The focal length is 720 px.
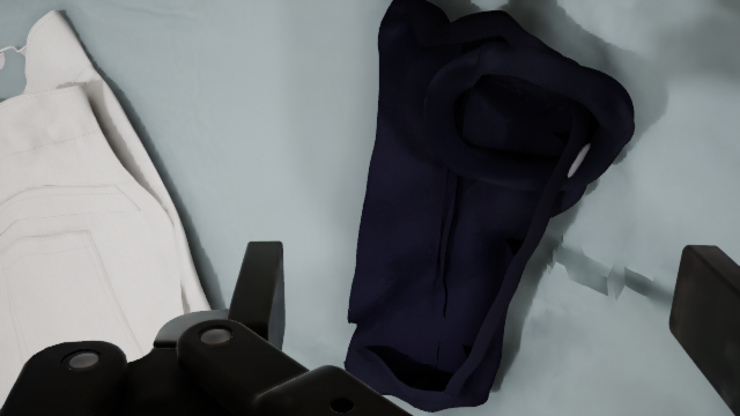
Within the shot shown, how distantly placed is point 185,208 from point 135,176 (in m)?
0.041

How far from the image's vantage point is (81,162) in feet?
1.569

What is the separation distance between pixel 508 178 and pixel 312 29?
14.8 cm

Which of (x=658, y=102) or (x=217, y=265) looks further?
(x=217, y=265)

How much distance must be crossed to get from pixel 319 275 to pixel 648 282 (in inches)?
7.41

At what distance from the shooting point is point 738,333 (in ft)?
0.441

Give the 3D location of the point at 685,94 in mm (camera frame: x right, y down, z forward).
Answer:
(145, -52, 333)

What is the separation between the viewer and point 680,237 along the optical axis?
1.158 ft

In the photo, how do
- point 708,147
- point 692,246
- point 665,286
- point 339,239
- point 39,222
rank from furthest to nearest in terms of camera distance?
point 39,222, point 339,239, point 665,286, point 708,147, point 692,246

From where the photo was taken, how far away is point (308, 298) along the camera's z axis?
0.451m

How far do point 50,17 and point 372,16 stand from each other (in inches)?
9.55

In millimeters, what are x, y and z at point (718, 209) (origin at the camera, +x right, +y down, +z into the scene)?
(165, 1, 342)

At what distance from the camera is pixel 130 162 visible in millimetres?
485

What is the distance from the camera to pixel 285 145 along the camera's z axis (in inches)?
17.18

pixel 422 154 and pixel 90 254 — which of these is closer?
pixel 422 154

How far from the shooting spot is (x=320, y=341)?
46.1 cm

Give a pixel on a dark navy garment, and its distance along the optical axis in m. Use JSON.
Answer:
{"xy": [464, 223], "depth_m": 0.359}

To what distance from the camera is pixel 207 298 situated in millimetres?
484
